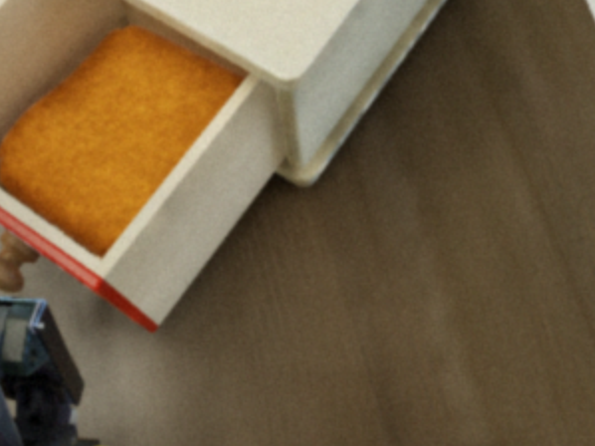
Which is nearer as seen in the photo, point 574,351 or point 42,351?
point 42,351

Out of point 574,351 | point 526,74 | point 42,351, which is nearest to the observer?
point 42,351

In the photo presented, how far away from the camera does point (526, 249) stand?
33.9cm

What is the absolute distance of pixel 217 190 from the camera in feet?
0.946

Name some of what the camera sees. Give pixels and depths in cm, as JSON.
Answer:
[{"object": "wooden chest", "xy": [255, 20], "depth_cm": 25.3}]

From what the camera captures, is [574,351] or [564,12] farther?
[564,12]

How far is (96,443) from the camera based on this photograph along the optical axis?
0.294 m

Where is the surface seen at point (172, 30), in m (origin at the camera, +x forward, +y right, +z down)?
(0.335, -0.062, -0.094)

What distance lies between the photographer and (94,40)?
342mm

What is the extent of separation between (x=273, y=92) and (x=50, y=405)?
0.148m

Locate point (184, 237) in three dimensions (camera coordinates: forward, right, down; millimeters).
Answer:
(285, -47, 6)

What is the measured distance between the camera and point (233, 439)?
0.316 m

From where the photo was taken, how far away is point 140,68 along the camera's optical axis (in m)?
0.315

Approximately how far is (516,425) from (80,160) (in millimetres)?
226

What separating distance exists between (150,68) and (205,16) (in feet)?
0.220

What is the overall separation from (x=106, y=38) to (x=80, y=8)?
0.062 ft

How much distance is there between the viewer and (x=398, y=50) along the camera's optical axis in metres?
0.364

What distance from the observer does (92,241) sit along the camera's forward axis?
0.291 m
